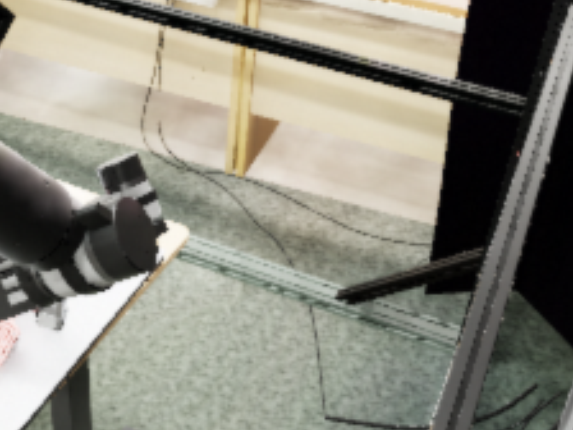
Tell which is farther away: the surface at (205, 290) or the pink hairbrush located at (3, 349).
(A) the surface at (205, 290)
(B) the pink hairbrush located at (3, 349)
A
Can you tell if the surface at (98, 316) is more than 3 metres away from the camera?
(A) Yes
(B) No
B
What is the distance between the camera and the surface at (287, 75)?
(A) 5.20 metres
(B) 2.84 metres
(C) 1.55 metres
B
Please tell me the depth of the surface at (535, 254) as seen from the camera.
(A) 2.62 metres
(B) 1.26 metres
A
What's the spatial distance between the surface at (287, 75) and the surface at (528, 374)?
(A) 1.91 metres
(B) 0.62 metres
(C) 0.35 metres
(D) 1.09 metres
D
